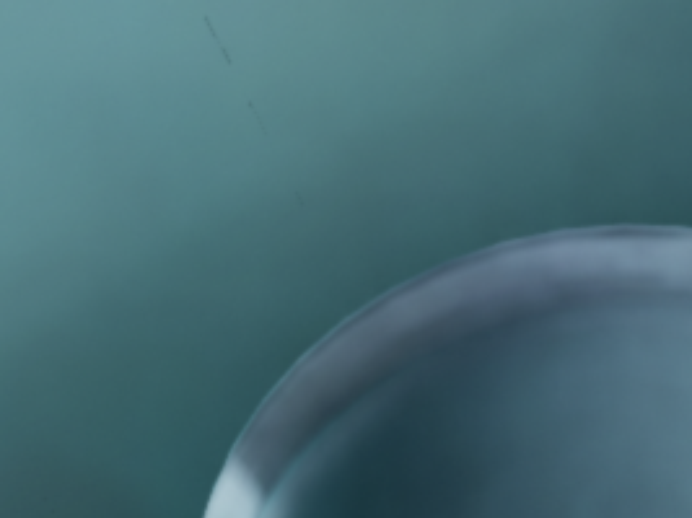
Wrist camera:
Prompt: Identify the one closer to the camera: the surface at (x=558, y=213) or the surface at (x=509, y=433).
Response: surface at (x=509, y=433)

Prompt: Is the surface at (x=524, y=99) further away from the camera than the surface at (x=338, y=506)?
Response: Yes

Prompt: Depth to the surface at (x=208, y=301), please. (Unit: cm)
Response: 18.6

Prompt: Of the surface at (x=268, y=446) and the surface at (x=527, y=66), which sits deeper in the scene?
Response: surface at (x=527, y=66)

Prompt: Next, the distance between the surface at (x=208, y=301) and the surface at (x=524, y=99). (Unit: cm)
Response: 3.3

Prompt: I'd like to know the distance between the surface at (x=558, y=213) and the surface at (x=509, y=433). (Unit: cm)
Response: 7.0

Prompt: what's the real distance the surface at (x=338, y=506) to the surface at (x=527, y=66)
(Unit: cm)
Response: 6.8

